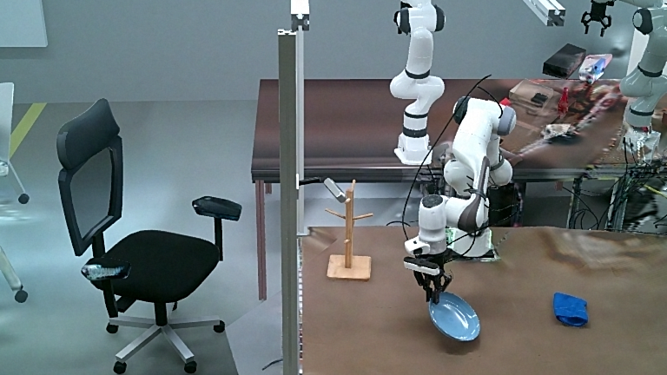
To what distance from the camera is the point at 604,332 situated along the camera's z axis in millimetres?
2916

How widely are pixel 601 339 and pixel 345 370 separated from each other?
88.4cm

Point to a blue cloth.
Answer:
[570, 309]

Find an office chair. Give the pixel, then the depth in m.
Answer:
(171, 273), 3.724 m

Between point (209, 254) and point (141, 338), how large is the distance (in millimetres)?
503

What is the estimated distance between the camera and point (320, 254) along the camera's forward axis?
3341 mm

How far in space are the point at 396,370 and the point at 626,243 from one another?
4.184 ft

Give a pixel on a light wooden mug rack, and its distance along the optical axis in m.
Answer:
[356,272], 3.210 m

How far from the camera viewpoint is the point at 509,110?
9.533ft

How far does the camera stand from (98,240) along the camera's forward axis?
3.91 m

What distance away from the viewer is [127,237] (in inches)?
157.77

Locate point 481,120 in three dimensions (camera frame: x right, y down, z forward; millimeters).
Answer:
(489, -222, 2824)

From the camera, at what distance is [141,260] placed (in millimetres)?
3806

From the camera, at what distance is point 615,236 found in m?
3.50

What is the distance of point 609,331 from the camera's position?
115.18 inches

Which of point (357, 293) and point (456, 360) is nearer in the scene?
point (456, 360)

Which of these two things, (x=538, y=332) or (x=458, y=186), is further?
(x=458, y=186)

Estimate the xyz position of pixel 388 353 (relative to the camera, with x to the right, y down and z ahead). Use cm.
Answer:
(18.1, 54.5, 279.8)

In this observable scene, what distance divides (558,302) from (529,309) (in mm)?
106

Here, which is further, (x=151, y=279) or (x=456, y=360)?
(x=151, y=279)
